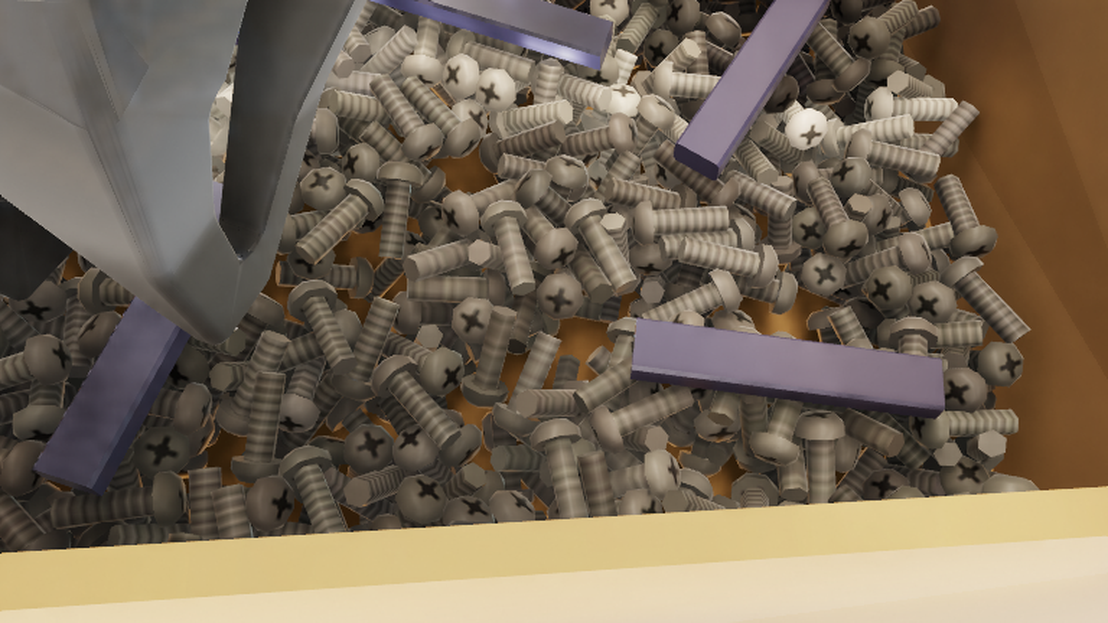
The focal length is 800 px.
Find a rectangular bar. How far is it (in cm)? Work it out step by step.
Position in the image: (108, 401)
Endpoints: (82, 382), (144, 418)
Span in the image = sqrt((144 - 82)^2 + (418 - 382)^2) = 72 px
Real span: about 1.0 cm
Depth = focal length * real span / span in the image = 800 * 1.0 / 72 = 11.1 cm
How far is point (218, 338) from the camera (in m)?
0.108
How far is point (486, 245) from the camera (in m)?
0.138
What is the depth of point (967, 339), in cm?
14.4
